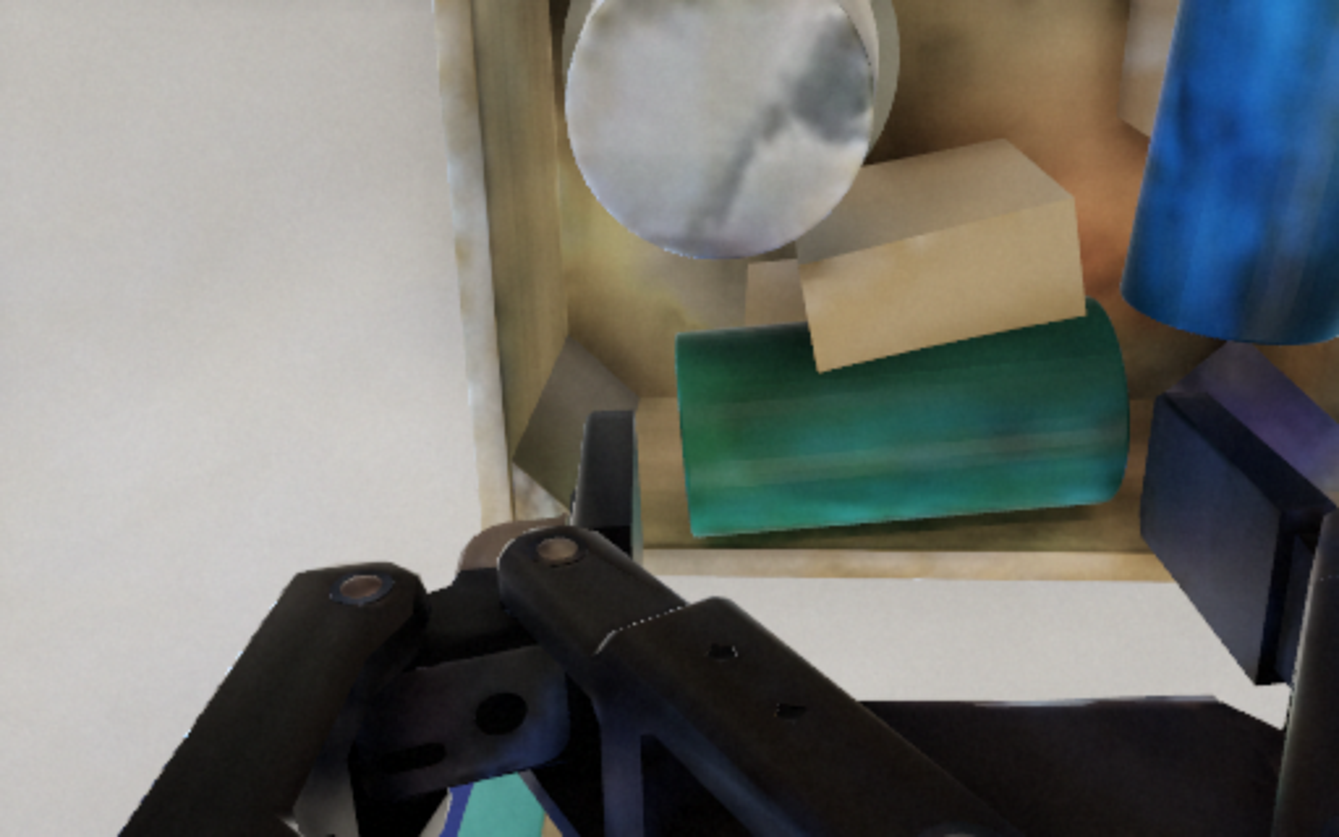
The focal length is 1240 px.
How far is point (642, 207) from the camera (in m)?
0.150
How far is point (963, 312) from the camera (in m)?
0.168
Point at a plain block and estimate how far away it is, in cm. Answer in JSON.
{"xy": [914, 262], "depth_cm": 16.5}
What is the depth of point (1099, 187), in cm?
21.4
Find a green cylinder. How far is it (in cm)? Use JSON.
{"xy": [1052, 406], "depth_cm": 16.5}
